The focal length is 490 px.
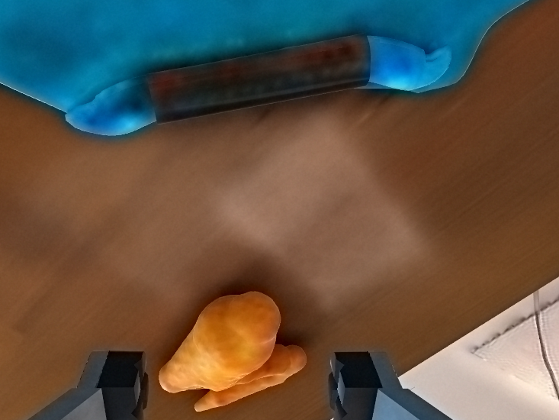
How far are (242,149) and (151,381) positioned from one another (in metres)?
0.106

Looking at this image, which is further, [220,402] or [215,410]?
[215,410]

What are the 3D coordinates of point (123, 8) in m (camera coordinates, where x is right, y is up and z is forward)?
(-0.033, 0.042, 0.106)

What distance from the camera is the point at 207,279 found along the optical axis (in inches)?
6.33

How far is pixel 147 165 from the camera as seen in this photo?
0.131m

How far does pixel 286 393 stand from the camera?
21.6 centimetres

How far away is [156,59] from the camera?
0.114 metres

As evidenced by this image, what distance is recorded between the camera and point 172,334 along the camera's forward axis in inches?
6.78

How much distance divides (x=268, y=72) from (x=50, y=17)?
0.047m

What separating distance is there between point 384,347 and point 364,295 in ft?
0.131

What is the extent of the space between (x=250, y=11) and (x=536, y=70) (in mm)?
84

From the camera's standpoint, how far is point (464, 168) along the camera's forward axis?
163 millimetres

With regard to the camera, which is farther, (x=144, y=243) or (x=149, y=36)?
(x=144, y=243)

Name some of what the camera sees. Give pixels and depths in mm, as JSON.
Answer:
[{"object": "orange chicken wing", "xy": [245, 357], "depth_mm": 150}]

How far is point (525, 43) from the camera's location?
0.468 ft

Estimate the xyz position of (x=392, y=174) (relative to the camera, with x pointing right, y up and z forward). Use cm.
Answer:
(3.4, 1.0, 15.7)

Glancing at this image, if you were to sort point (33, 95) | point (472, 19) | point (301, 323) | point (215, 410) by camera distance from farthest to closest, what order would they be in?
point (215, 410) → point (301, 323) → point (472, 19) → point (33, 95)

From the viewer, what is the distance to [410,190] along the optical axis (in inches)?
6.40
